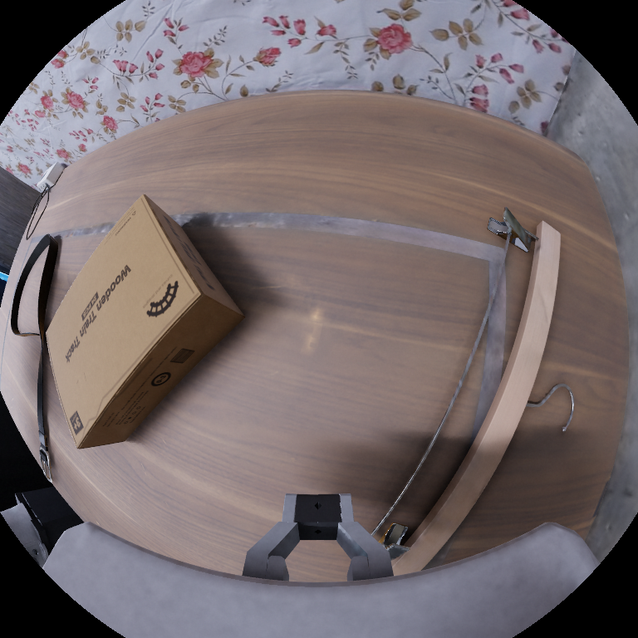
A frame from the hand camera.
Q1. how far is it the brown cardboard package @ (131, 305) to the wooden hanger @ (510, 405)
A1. 294 mm

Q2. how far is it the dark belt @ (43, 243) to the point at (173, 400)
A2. 564 mm

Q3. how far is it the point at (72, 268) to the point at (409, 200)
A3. 503 mm

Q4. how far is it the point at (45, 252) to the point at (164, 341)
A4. 576 mm

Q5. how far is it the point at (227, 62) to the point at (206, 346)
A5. 436 mm

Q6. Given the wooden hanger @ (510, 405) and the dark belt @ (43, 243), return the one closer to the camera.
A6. the wooden hanger

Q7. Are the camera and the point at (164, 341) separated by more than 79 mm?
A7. yep

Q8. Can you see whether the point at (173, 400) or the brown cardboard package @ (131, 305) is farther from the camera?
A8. the point at (173, 400)

